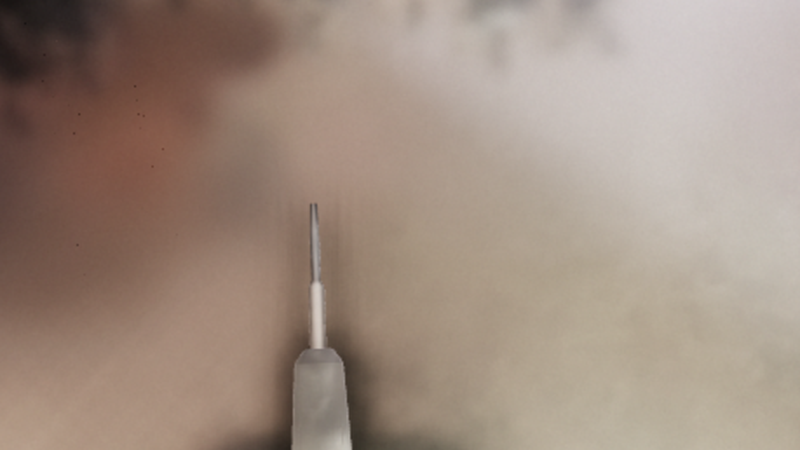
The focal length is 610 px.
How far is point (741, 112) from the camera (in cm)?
15.9
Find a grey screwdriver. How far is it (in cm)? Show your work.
Pixel: (325, 429)
Endpoints: (292, 411), (348, 410)
Apparent size = sqrt((348 - 292)**2 + (411 - 410)**2) = 56 px
Actual size ~ 1.2 cm
Depth = focal length * actual size / apparent size = 610 * 1.2 / 56 = 13.1 cm
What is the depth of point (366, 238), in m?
0.148
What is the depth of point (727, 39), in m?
0.164
